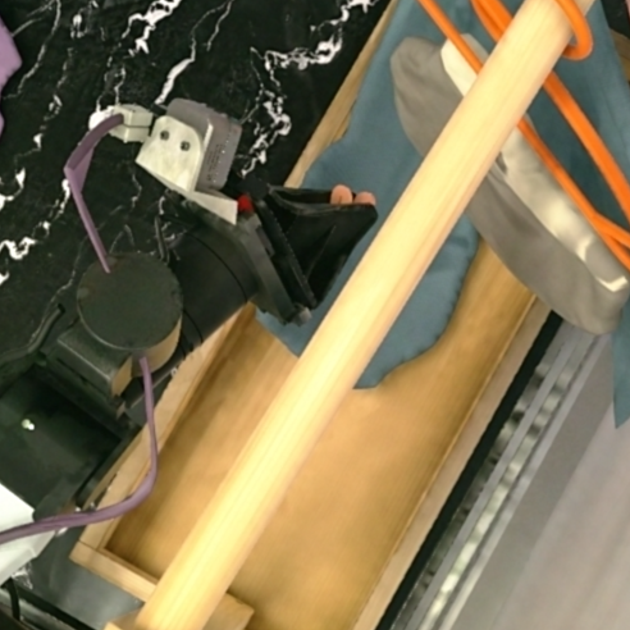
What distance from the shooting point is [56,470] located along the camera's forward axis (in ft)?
3.096

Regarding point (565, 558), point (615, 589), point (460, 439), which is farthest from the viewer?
point (460, 439)

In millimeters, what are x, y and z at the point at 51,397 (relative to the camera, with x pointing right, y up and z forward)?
(-149, -47, 963)

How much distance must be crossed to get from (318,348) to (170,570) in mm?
124

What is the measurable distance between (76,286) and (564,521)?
43.2 cm

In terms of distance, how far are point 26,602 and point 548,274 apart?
0.506 meters

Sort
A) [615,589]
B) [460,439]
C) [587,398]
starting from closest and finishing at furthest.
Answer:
[615,589] < [460,439] < [587,398]

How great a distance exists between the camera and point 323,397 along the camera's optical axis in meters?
0.792

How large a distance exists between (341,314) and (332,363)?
24mm

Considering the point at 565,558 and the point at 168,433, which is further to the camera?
the point at 168,433

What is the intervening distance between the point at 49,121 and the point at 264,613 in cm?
43.6

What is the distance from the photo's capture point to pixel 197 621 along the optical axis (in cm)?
78.5

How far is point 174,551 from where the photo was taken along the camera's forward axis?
1.342 m

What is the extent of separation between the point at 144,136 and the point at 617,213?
33.3 centimetres

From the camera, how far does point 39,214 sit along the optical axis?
1380 millimetres

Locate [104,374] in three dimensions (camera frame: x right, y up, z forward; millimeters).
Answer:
(-111, -31, 897)

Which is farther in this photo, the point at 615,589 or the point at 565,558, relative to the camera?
the point at 565,558

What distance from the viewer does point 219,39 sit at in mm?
1396

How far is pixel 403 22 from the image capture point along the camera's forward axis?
51.59 inches

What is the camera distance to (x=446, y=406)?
1.353 metres

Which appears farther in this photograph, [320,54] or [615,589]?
[320,54]

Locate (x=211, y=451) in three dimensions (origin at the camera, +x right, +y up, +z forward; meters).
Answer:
(-0.082, -0.109, 1.350)

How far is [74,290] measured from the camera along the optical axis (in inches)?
54.06
